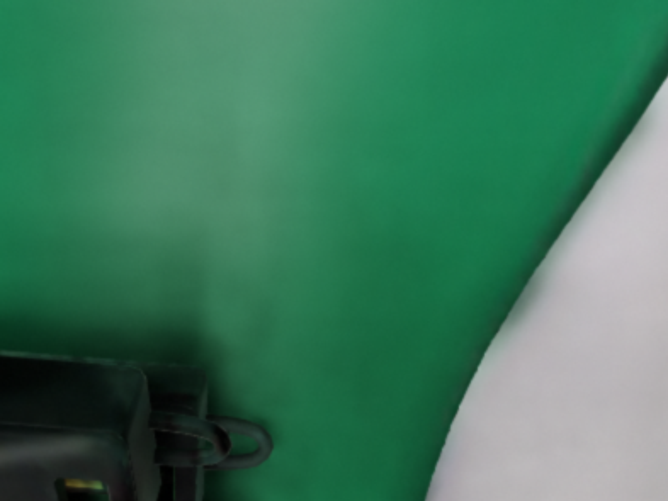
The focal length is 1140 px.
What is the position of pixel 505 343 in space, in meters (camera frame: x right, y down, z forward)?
(0.033, 0.018, 0.218)

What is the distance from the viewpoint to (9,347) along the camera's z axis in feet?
0.76

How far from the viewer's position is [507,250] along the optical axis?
8.53 inches

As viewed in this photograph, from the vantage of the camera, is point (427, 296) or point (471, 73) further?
point (427, 296)

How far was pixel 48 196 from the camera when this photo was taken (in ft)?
0.71

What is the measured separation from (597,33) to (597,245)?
3.9cm

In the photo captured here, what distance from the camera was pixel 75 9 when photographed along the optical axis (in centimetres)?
20.0

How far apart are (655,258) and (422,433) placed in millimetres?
62

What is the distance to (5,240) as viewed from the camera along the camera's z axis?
0.22 m

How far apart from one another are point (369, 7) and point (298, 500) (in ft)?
0.36

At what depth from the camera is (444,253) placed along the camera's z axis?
21.8cm

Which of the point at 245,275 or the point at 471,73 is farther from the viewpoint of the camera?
the point at 245,275

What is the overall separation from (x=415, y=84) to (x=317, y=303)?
49 millimetres

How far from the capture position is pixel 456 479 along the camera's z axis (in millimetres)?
234

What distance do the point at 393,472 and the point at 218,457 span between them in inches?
2.00

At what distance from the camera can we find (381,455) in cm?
24.0

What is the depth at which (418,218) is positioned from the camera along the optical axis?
215mm

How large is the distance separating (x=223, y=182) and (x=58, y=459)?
0.192ft

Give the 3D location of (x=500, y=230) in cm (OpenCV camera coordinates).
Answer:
(3.2, -0.4, 21.5)

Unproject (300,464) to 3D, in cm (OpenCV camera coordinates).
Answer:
(-0.7, 4.5, 24.2)
